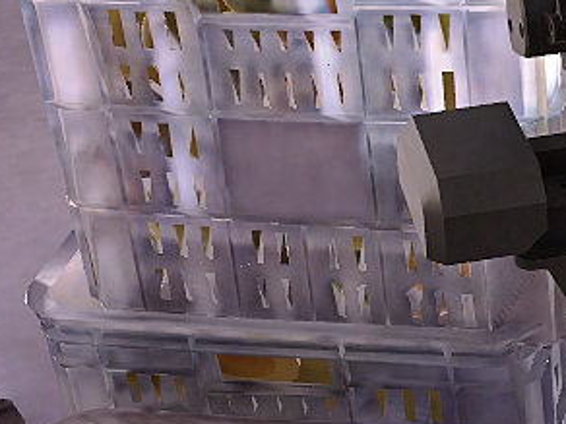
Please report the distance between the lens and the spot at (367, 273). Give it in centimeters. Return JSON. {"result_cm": 98.4}
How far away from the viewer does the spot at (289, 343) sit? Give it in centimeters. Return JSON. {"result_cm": 101.5}
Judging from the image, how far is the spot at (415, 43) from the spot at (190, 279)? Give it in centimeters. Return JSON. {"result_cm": 23.6}
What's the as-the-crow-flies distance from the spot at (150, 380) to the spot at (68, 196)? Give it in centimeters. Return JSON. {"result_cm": 13.6}
